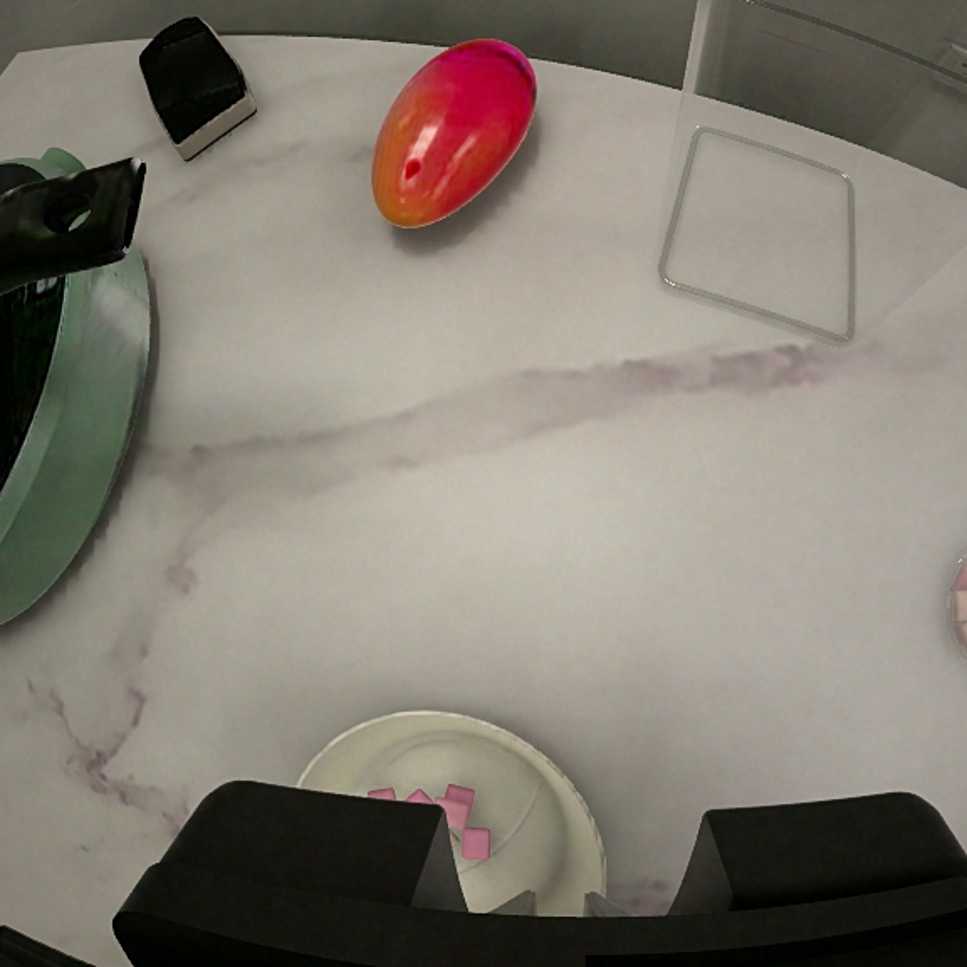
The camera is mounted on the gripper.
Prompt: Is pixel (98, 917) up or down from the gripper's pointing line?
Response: Move the gripper down.

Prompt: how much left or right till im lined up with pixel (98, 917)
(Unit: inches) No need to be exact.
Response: Probably 10 inches left.

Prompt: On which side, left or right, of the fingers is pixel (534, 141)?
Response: Hmm, left.

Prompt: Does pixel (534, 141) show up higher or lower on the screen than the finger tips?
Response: Pixel (534, 141) is higher in the photo.

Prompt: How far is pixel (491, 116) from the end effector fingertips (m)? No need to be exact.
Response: Roughly 0.30 meters.

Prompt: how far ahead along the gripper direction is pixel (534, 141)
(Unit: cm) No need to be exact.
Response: 25 centimeters more.

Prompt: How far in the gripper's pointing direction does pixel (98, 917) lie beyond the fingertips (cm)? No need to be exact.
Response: Roughly 7 centimeters.

